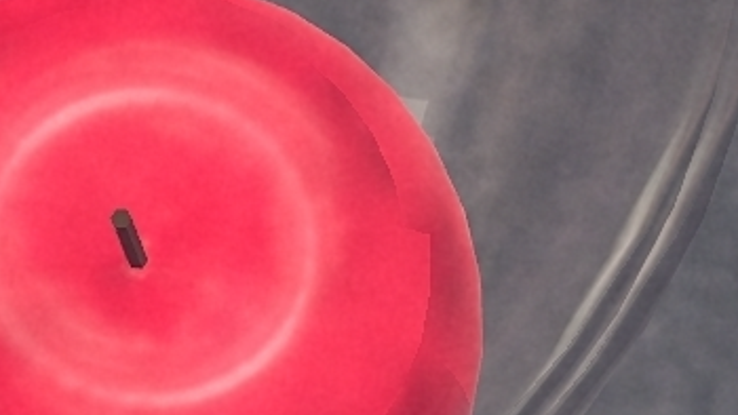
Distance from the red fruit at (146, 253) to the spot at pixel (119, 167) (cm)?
The Euclidean distance from the spot at pixel (119, 167) to the red fruit at (146, 253) measures 0.9 cm.

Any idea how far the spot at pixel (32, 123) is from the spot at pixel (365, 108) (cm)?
The spot at pixel (32, 123) and the spot at pixel (365, 108) sit about 3.2 cm from each other.

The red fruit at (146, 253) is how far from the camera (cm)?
The depth at the red fruit at (146, 253) is 59.7 cm.

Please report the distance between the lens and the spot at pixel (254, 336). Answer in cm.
From where the picture was taken, the spot at pixel (254, 336) is about 58.9 cm away.

